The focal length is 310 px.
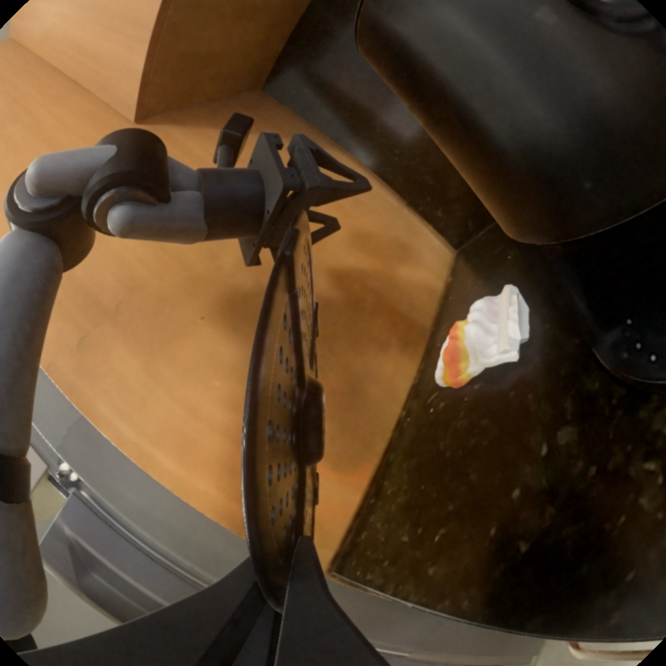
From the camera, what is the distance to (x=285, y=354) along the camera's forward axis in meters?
0.08

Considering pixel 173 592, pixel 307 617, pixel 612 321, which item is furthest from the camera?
pixel 173 592

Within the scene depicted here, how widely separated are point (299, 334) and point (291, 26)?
0.66 meters

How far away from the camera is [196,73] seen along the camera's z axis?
0.34m

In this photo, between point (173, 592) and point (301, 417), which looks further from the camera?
point (173, 592)

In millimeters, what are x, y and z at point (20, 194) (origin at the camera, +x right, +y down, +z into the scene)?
(-180, -80, 100)

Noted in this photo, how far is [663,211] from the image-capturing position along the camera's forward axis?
13.4 centimetres

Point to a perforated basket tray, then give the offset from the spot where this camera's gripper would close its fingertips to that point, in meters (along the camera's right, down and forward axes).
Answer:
[291,389], offset (-0.001, -0.046, 0.014)

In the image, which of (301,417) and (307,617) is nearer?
(307,617)

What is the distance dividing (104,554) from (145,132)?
377mm

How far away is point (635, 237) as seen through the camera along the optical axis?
0.16 metres

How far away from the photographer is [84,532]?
7.81 inches

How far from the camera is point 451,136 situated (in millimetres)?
105

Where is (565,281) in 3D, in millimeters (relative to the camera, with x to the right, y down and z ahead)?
(141, -31, 150)

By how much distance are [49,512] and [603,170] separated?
2.005 feet

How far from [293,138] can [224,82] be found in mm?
398

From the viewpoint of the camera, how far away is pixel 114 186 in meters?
0.13

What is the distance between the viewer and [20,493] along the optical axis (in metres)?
0.08
